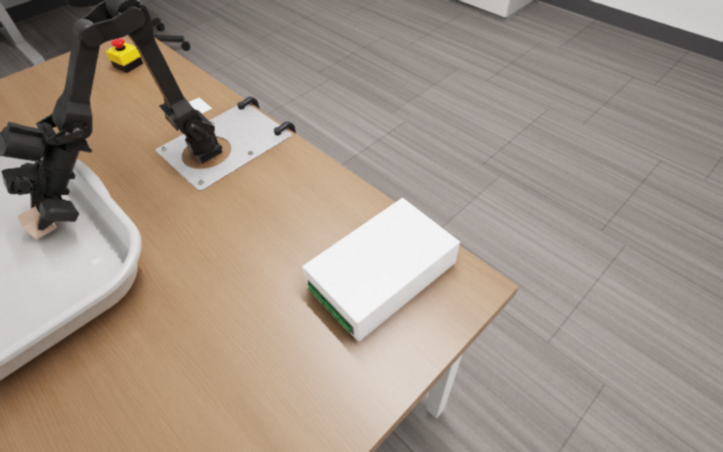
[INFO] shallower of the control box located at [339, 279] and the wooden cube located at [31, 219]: The control box
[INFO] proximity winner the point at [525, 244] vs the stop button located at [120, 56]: The stop button located at [120, 56]
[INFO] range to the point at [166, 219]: 103.5 cm
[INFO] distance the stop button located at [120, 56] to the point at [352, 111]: 130.0 cm
